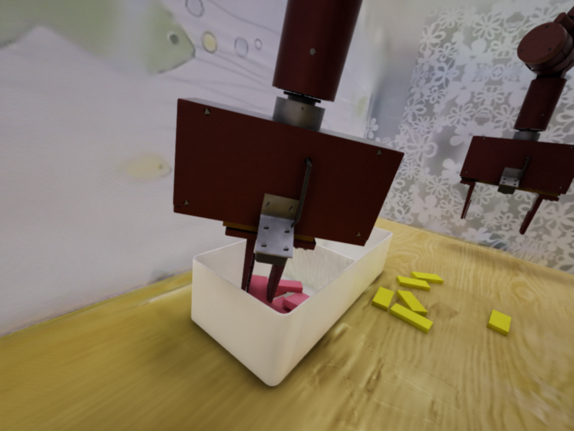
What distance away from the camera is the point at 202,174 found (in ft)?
0.603

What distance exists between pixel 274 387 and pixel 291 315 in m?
0.068

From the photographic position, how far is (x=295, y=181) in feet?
0.621

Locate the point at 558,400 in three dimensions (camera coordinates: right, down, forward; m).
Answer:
(0.247, 0.168, 0.229)

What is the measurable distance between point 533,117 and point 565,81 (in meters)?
0.068

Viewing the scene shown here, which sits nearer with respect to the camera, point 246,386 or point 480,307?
point 246,386

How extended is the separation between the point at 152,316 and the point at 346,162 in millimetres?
241

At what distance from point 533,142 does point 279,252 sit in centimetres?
55.4

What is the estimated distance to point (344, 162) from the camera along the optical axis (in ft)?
0.606

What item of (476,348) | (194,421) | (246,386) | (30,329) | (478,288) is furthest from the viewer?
(478,288)

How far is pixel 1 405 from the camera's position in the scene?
0.542ft

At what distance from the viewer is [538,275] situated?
1.676 feet

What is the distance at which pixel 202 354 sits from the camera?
22.3cm

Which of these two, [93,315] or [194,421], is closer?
[194,421]

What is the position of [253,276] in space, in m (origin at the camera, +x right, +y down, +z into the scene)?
(-0.037, 0.067, 0.277)

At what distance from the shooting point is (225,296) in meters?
0.217

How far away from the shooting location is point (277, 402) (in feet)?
0.631
